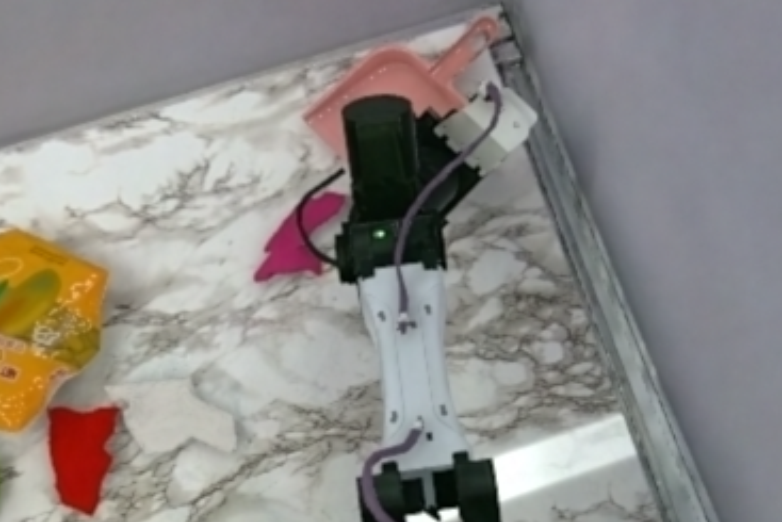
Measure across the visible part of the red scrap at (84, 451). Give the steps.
Real size ~ 9.2 cm
Opposite edges: (84, 411), (84, 513)
Apparent size = 513 - 411 = 102 px
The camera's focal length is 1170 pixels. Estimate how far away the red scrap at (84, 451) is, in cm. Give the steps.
Depth = focal length * real size / apparent size = 1170 * 9.2 / 102 = 105.5 cm
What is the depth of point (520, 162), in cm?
118.6
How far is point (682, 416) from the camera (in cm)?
111.0
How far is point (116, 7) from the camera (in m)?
1.05
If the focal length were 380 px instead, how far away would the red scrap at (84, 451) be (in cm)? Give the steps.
Depth = focal length * real size / apparent size = 380 * 9.2 / 102 = 34.3 cm
